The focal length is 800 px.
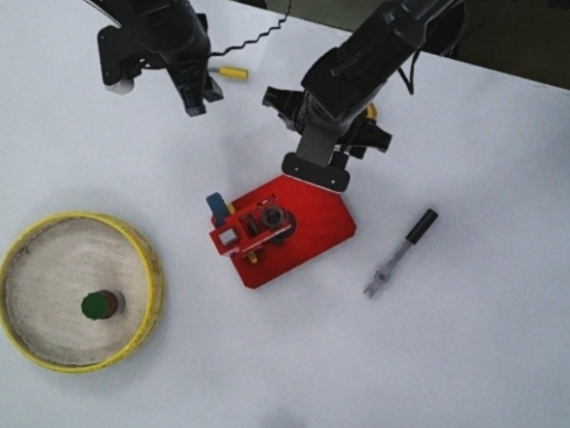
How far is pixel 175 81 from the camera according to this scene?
2.990ft

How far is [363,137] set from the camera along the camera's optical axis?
96.2 cm

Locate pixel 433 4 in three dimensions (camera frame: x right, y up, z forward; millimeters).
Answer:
(140, 198, 754)

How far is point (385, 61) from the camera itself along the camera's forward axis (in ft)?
2.550

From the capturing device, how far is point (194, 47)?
88.6 cm

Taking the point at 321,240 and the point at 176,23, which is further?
the point at 321,240

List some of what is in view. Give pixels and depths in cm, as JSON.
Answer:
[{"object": "lever", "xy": [419, 226], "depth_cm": 107.6}, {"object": "cap", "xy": [95, 309], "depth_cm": 100.6}, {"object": "yellow rimmed basket", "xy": [4, 316], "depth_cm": 107.1}]

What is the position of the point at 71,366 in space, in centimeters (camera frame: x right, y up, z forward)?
(-28.4, -20.3, 107.7)

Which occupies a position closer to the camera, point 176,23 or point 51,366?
point 176,23

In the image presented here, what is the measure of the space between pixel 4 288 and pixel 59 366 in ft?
0.427

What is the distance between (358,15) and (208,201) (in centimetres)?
73.1

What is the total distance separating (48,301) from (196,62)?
1.341 ft

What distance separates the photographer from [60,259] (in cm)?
109.8

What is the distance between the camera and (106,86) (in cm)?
90.0

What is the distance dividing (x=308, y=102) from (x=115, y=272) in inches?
15.35

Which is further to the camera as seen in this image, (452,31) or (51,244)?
(452,31)

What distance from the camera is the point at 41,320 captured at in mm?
1094

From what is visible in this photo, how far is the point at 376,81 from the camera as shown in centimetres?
79.3
